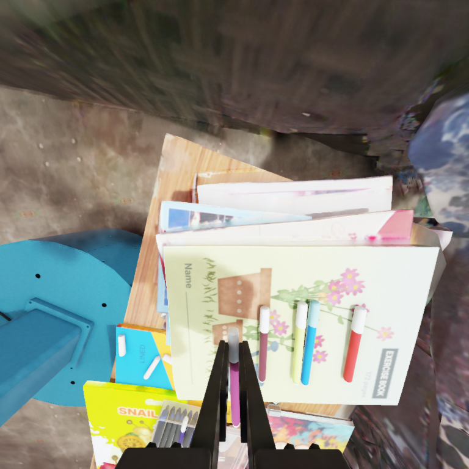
Input: Is the separation between the blue felt pen at (x=305, y=381) and the tool tip below 20 cm? Yes or no?
Output: Yes
Input: Is the separation between the lime felt pen at (x=295, y=378) and the tool tip below 18 cm? Yes or no?
Output: Yes
Input: Is the separation between the red felt pen at (x=358, y=322) and the tool tip below 16 cm? Yes or no?
Output: Yes
Input: Is the separation between the maroon felt pen at (x=262, y=351) and the tool tip below 2 cm? Yes or no?
Output: No
